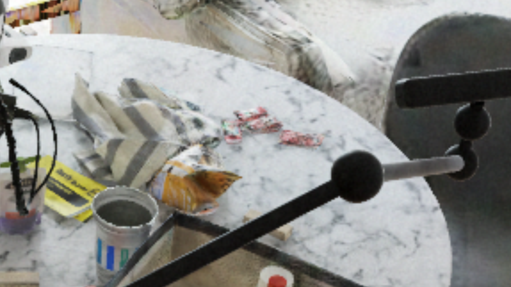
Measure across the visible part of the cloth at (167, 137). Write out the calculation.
Physical size: about 24.7 cm
Edges: (75, 126), (220, 144)
Size in pixels = sqrt((220 - 75)^2 + (144 - 126)^2) = 146 px
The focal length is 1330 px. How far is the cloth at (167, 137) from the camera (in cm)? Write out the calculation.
Depth = focal length * physical size / size in pixels = 1330 * 24.7 / 146 = 225.0 cm
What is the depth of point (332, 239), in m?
2.080
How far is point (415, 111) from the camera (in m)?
2.747
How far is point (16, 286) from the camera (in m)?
1.892
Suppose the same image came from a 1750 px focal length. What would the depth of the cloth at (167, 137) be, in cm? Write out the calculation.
Depth = focal length * physical size / size in pixels = 1750 * 24.7 / 146 = 296.1 cm
